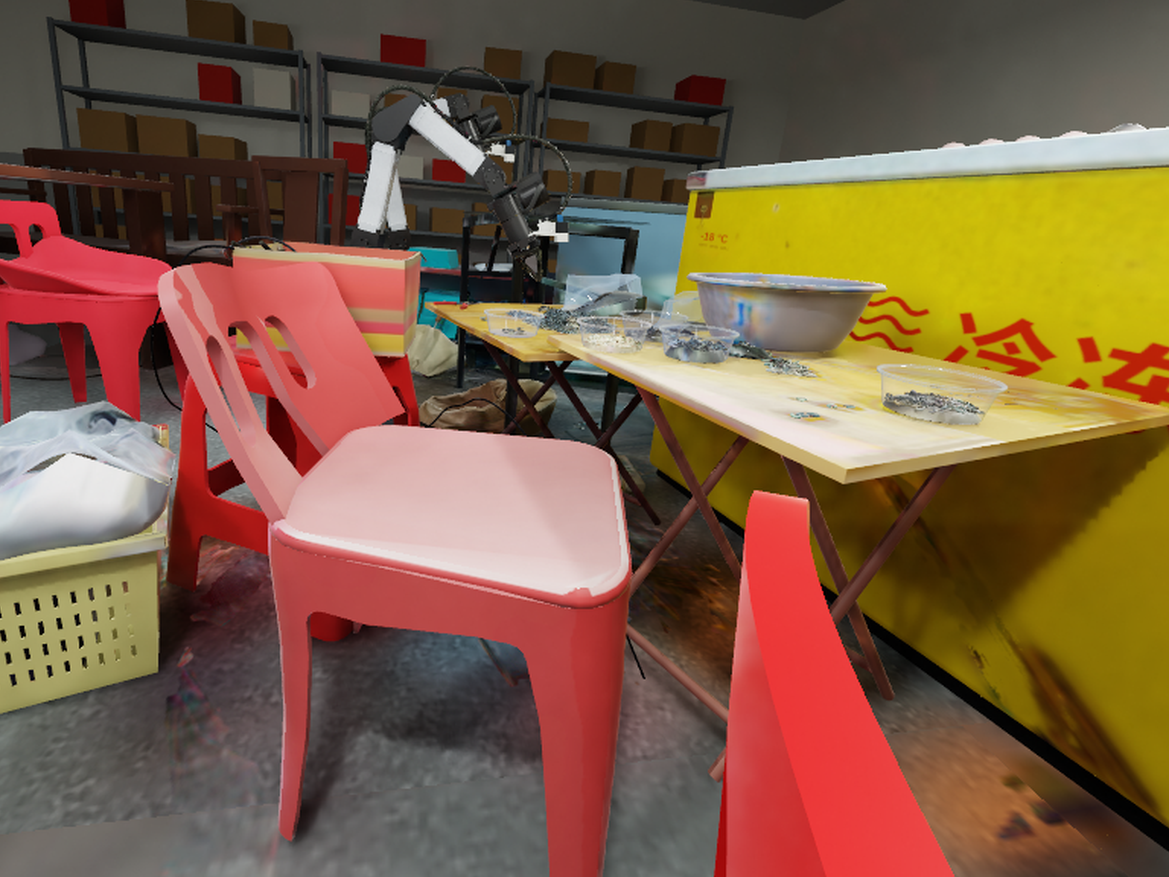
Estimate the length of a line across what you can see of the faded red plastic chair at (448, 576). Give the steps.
Actual size ≈ 39.5 cm
Endpoints: (277, 615), (628, 536)
Size in pixels = sqrt((628 - 277)^2 + (615 - 536)^2) = 360 px
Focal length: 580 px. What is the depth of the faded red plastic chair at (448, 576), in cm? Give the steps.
Depth = focal length * actual size / size in pixels = 580 * 39.5 / 360 = 63.6 cm
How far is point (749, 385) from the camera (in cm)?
71.1
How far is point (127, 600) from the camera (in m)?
0.83
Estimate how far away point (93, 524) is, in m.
0.75
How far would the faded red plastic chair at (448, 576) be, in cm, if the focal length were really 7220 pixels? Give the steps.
Depth = focal length * actual size / size in pixels = 7220 * 39.5 / 360 = 792.2 cm
